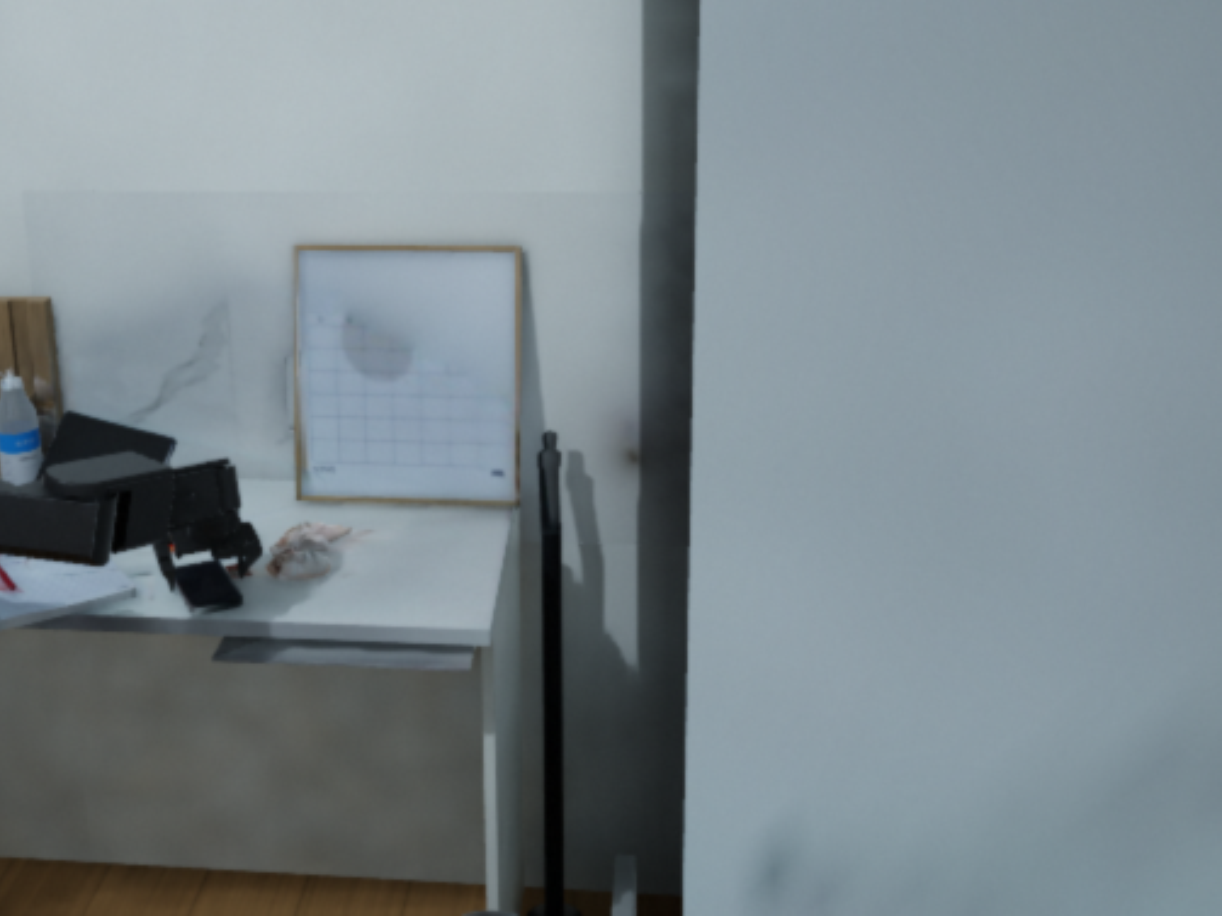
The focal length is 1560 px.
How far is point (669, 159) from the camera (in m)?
2.430
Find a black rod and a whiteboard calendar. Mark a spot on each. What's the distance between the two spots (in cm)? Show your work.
Black rod: at (555, 722), depth ≈ 259.7 cm
Whiteboard calendar: at (402, 375), depth ≈ 253.1 cm
Gap in the image plane ≈ 63.1 cm
Depth gap = 259.7 − 253.1 = 6.6 cm
Straight-line distance = √(gap in the image plane² + depth gap²) = √(63.1² + 6.6²) = 63.4 cm
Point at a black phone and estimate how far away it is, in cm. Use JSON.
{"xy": [210, 579], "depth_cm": 227.1}
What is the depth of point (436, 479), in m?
2.542
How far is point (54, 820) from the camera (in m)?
2.921
